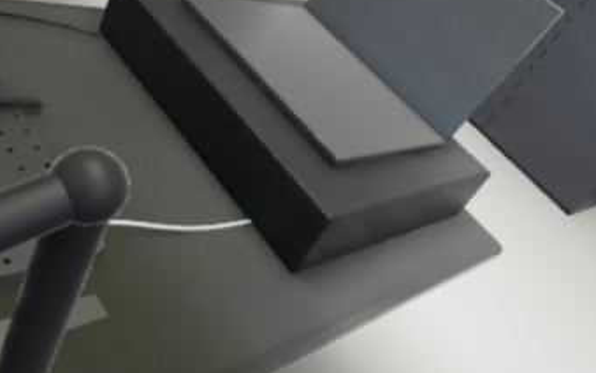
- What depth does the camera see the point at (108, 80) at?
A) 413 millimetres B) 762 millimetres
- B) 762 millimetres
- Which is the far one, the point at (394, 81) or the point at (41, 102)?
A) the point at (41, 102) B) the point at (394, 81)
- B) the point at (394, 81)
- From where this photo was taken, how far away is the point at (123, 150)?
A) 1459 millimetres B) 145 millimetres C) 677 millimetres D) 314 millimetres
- C) 677 millimetres
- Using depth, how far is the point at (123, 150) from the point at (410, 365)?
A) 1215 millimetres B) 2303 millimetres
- A) 1215 millimetres
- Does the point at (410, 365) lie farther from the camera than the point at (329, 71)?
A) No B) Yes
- B) Yes
